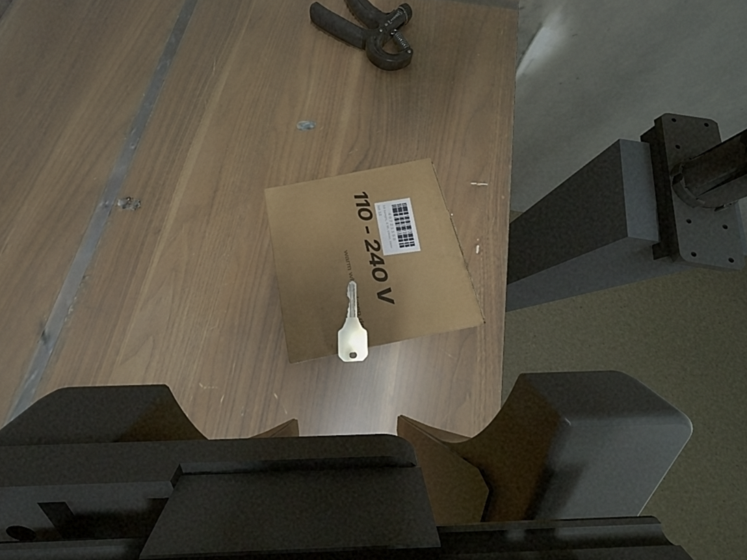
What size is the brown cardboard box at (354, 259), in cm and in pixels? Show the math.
Real size ≈ 15.2 cm
Opposite edges: (276, 276), (459, 238)
Size in pixels = sqrt((459 - 276)^2 + (276 - 238)^2) = 187 px
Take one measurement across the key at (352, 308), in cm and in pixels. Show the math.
Real size ≈ 6.1 cm
Opposite edges: (352, 280), (352, 361)
Size in pixels = 361 - 280 = 81 px
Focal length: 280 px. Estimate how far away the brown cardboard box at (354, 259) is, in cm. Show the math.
Depth = focal length * real size / size in pixels = 280 * 15.2 / 187 = 22.8 cm
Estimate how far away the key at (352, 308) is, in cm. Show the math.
Depth = focal length * real size / size in pixels = 280 * 6.1 / 81 = 21.1 cm
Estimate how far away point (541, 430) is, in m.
0.044
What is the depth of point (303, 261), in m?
0.224
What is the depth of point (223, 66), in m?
0.383
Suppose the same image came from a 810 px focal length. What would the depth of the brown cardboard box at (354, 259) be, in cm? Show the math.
Depth = focal length * real size / size in pixels = 810 * 15.2 / 187 = 65.8 cm
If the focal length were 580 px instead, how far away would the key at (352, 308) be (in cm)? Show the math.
Depth = focal length * real size / size in pixels = 580 * 6.1 / 81 = 43.7 cm
